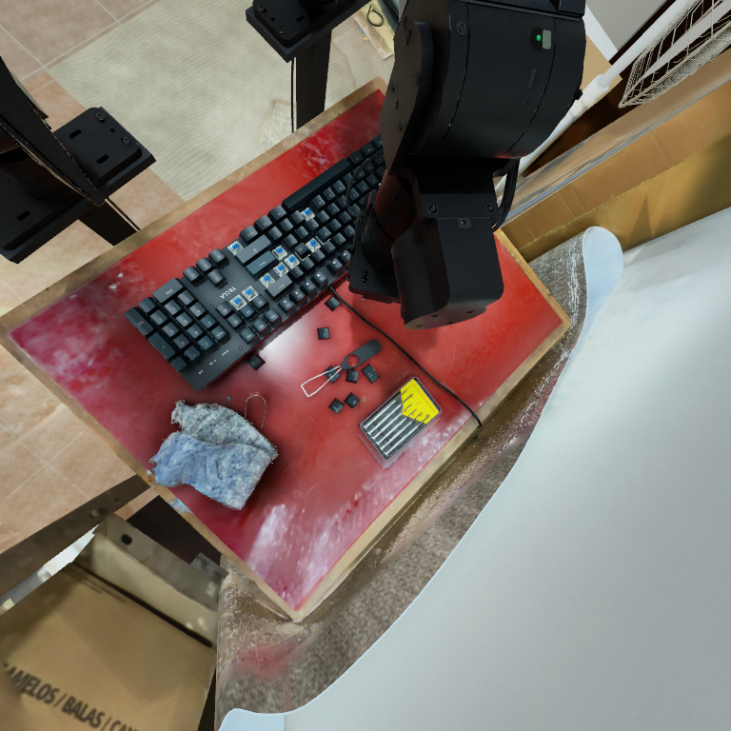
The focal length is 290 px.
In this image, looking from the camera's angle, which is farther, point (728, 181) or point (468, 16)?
point (728, 181)

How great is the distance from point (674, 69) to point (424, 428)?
2.424 feet

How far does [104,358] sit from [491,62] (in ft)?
1.54

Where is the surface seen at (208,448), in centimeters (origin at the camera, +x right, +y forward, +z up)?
(-18.4, 34.5, -9.8)

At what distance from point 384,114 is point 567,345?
50.8cm

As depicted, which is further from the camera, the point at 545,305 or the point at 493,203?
the point at 545,305

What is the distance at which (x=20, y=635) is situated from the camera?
295 millimetres

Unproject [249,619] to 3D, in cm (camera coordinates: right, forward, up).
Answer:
(-14.9, 37.8, -32.7)

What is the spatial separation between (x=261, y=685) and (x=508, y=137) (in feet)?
1.67

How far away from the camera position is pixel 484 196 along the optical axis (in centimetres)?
17.6

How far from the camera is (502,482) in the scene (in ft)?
1.27

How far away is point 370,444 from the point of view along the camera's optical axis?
440 millimetres

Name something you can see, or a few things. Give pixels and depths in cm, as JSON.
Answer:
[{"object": "black keyboard", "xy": [244, 313], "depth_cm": 37.3}, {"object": "white pedestal fan", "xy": [587, 101], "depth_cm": 75.6}, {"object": "dark grey keycap puller", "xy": [362, 353], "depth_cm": 43.8}, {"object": "blue-grey cloth rag", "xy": [209, 447], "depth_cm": 34.7}]

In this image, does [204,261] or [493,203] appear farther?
[204,261]

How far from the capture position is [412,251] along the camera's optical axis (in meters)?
0.19

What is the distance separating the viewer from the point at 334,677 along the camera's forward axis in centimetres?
31.5

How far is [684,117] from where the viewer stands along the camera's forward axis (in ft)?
1.58

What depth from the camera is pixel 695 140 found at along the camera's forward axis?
493 mm
